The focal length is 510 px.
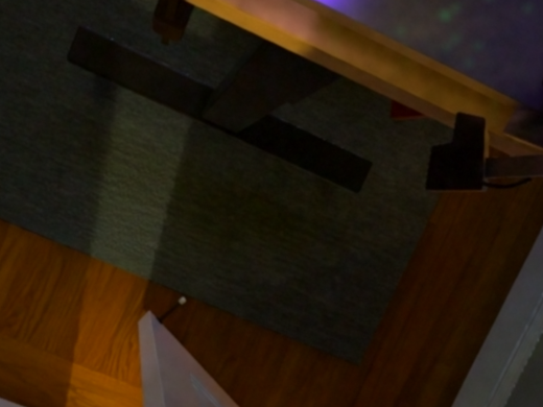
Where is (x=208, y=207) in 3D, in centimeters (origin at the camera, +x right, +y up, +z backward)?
(-14.8, -1.1, -117.9)

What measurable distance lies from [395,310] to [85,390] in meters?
0.776

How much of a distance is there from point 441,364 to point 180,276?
2.293 feet

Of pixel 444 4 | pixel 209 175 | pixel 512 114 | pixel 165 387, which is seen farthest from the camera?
pixel 209 175

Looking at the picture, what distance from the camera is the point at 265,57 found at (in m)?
0.584

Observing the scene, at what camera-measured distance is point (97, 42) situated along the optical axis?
0.999 metres

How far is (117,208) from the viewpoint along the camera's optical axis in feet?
3.687

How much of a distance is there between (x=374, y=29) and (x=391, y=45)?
0.061ft

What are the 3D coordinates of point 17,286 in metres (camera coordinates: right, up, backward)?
(-0.573, -0.185, -1.071)

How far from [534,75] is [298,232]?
0.866 meters

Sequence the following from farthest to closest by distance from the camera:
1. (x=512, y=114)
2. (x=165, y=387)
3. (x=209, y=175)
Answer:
(x=209, y=175) → (x=165, y=387) → (x=512, y=114)

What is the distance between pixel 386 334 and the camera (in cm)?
130.8

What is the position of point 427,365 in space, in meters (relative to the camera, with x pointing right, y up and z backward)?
(0.382, -0.412, -1.338)

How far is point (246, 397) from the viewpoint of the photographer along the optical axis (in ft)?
3.995

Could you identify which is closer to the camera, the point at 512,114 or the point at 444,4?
the point at 444,4

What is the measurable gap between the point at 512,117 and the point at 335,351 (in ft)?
3.156

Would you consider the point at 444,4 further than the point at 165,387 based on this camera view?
No

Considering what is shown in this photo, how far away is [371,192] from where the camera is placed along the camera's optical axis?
4.201 ft

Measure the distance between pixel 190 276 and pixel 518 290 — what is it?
2.638 ft

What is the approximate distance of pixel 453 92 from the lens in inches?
15.39

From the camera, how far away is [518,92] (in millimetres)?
388

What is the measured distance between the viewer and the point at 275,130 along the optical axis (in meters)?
1.096
